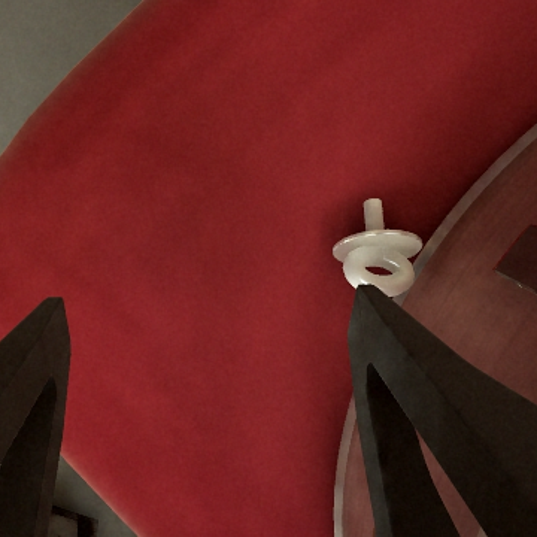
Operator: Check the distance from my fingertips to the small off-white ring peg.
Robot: 9.6 centimeters
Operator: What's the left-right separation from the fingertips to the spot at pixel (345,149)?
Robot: right: 4.4 centimeters
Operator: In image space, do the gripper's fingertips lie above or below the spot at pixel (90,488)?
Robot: above
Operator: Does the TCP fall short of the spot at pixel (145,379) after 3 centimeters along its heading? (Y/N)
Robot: Y
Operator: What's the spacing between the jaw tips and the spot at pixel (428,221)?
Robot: 12.4 centimeters
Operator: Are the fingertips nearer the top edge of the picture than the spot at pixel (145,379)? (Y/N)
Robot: Y
